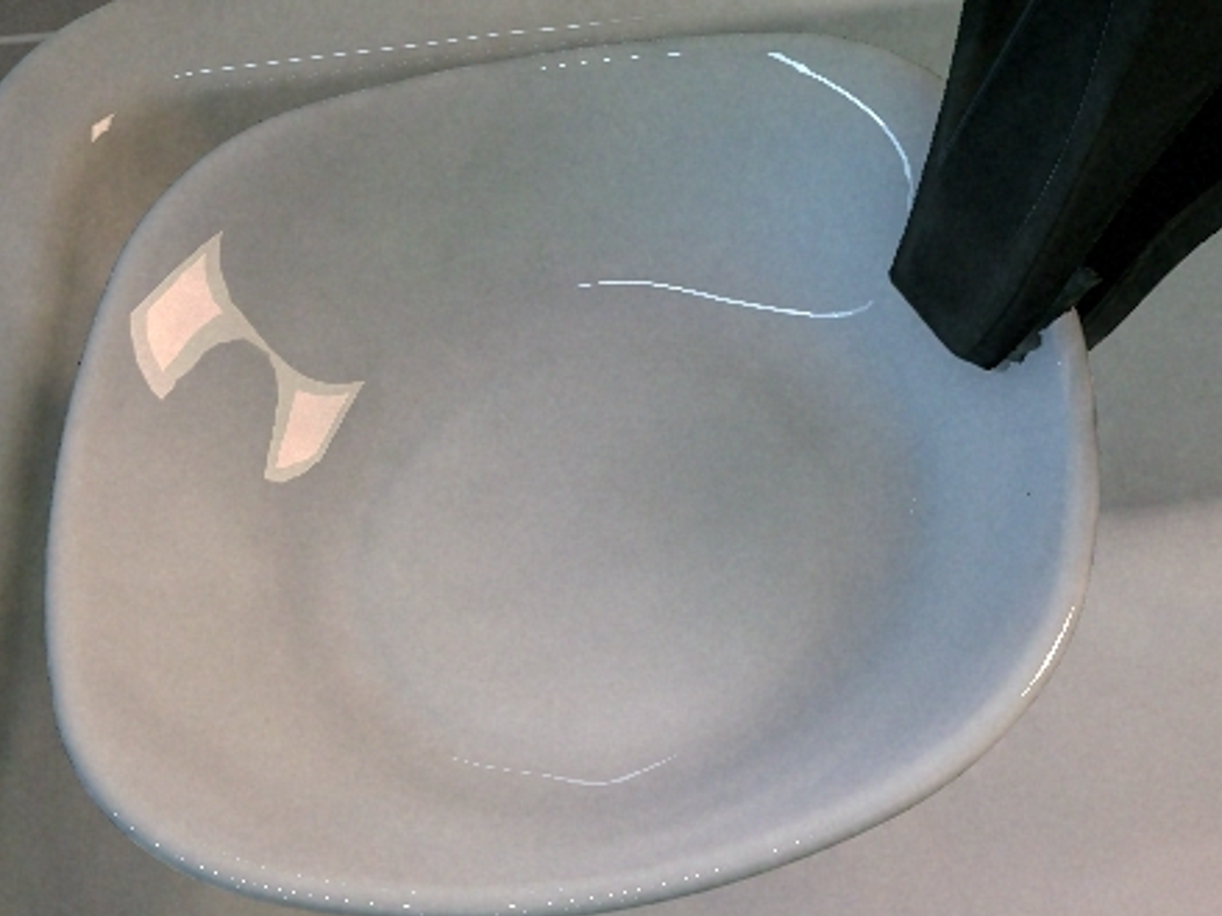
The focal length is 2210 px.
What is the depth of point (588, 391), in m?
0.301
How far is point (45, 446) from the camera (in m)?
0.329
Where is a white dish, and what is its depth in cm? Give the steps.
Position in the image: (335, 613)
Edges: (45, 558), (1096, 408)
Size in pixels = √((1096 - 45)² + (558 - 408)²) = 1062 px
Physical size ≈ 12.7 cm
Depth = focal length · physical size / size in pixels = 2210 · 12.7 / 1062 = 26.4 cm
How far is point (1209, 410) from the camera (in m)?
0.445
